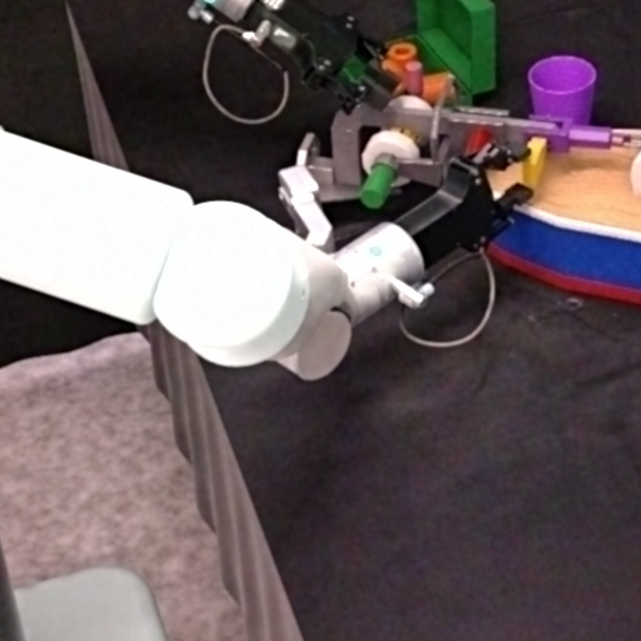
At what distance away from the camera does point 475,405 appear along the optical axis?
150.2 cm

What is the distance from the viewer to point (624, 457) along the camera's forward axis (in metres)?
1.440

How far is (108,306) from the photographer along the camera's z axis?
42.46 inches

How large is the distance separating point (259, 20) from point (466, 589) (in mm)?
535

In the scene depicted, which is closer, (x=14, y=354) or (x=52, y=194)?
(x=52, y=194)

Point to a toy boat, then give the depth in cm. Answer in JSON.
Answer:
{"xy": [600, 235], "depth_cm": 153.8}

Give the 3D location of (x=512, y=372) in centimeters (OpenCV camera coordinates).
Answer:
(16.3, 4.4, 152.9)

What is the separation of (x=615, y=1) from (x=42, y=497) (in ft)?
3.546

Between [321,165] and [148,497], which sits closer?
[321,165]

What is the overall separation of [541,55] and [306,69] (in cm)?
41.6

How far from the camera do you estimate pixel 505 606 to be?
1336mm

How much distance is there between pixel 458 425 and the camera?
1486mm

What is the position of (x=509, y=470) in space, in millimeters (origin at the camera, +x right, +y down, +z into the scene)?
(150, 119, 1442)

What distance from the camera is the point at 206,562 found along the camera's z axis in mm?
2403

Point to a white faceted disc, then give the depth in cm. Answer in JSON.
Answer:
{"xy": [398, 143], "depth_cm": 159.1}

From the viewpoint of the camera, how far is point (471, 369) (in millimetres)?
1536

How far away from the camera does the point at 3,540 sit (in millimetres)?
2472

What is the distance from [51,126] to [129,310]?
1.445m

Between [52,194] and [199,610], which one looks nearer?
[52,194]
